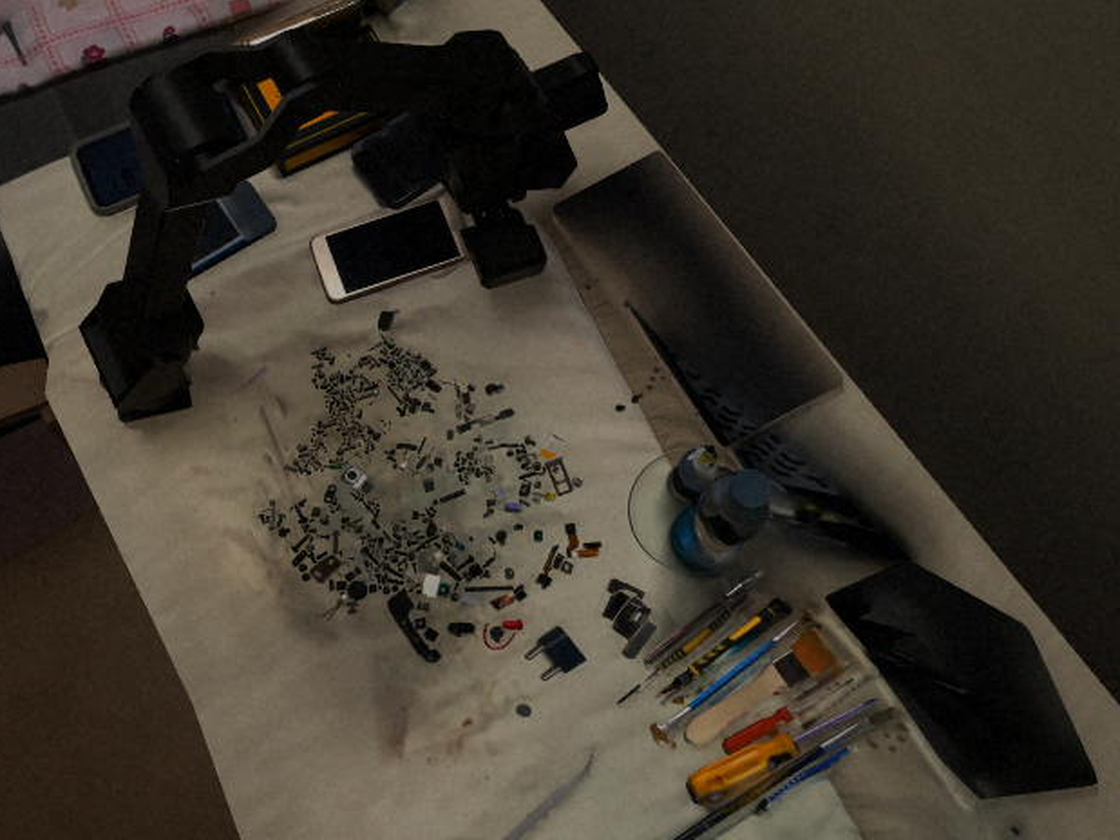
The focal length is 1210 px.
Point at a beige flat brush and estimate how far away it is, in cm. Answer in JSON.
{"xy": [807, 665], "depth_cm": 102.9}
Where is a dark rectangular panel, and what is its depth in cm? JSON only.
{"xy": [673, 241], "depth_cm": 116.7}
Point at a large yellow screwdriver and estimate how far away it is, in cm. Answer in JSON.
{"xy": [753, 757], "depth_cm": 98.4}
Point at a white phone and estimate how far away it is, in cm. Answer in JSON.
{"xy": [344, 270], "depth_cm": 115.2}
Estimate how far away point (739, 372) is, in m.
1.119
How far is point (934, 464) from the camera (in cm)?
145.3
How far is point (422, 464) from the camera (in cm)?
108.9
